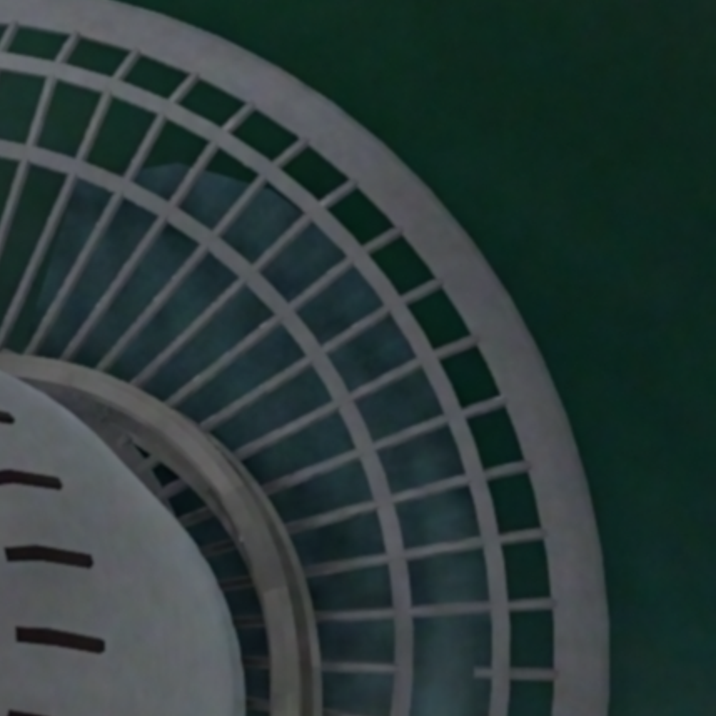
depth to the point at (114, 389) (millimeters):
282
the point at (359, 406) camera range (millimeters):
316
the point at (19, 186) depth from viewpoint (millimeters):
305
point-to-point distance the point at (109, 92)–the point at (359, 406) (millimeters):
65
the point at (109, 92)/the point at (14, 509) farther from lens:
point at (109, 92)
the point at (77, 576) depth value (millimeters):
200
the point at (136, 693) range from camera (millimeters):
210
